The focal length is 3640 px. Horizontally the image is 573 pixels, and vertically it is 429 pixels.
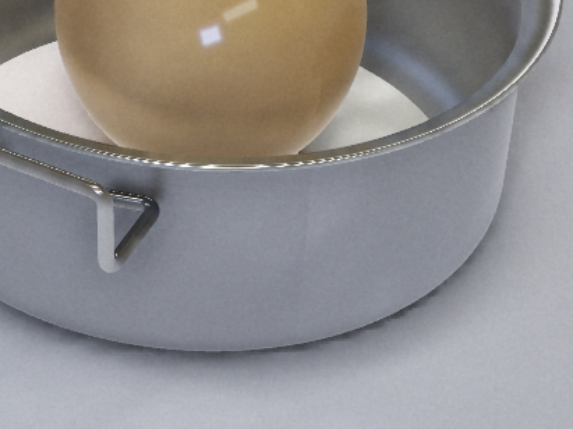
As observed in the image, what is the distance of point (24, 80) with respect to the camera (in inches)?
21.68

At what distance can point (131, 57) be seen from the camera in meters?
0.503

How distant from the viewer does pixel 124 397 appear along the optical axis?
0.494 m

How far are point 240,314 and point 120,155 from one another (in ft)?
0.109

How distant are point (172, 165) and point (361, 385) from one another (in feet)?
0.156

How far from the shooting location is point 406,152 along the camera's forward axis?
488 mm

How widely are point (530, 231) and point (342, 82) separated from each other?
3.9 cm

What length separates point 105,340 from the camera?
50.3 centimetres

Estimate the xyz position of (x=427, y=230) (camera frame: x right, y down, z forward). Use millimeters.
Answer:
(19, 2, 501)

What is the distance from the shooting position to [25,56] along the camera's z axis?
55.6 centimetres

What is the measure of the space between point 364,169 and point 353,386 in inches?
1.29

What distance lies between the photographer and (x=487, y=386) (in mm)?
501

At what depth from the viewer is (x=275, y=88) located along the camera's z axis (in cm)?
50.3

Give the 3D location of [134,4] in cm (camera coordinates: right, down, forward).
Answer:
(-2.1, -2.9, 50.2)
